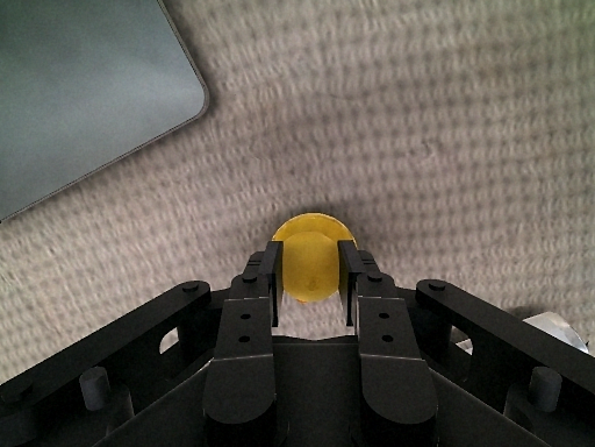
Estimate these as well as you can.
Query: checking depth order, the small yellow toy at [308, 270] or the spot at [308, 193] nearer the camera?
Result: small yellow toy at [308, 270]
Query: Distance of the spot at [463, 364] from the lens (inches)? Number only.
Result: 4.0
Query: how far behind the spot at [157, 388], depth-wise, is the spot at [328, 30] (inches)? Number only.
Result: 2.8
Query: distance from camera to the spot at [54, 314] (inches)? Number only.
Result: 8.4
Query: Report the depth difference of the spot at [252, 155] with respect to the spot at [404, 389]. Answer in inches. Number only.
Result: 4.9
Query: How far is the small yellow toy at [308, 270] away from the spot at [463, 364] (inches)? Number only.
Result: 2.5
